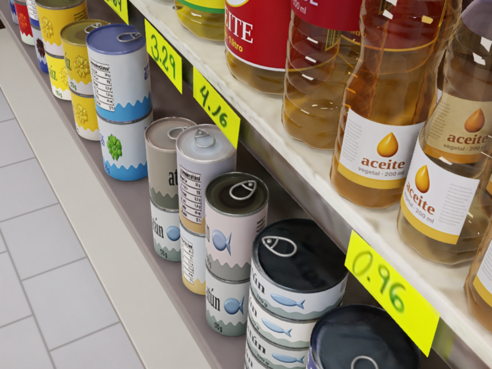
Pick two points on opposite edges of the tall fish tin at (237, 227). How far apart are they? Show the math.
True span ≈ 10.8 cm
Endpoints: (237, 172), (237, 281)
Span in the image = 281 − 172 = 109 px
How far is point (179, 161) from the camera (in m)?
0.611
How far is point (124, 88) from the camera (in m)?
0.771
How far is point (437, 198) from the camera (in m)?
0.289
